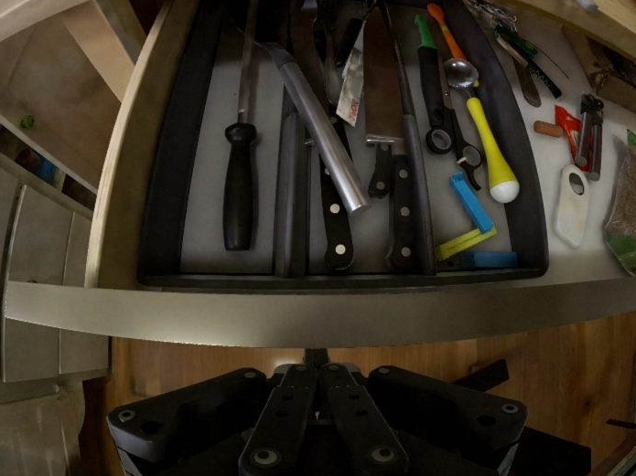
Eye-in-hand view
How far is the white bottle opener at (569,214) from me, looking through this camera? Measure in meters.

0.283 meters

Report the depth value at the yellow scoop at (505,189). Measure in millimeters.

253 millimeters

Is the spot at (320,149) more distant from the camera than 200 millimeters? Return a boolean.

True

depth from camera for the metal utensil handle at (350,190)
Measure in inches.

9.3 inches

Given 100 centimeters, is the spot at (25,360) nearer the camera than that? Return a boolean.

True

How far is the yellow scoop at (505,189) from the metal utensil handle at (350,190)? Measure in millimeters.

146 millimeters

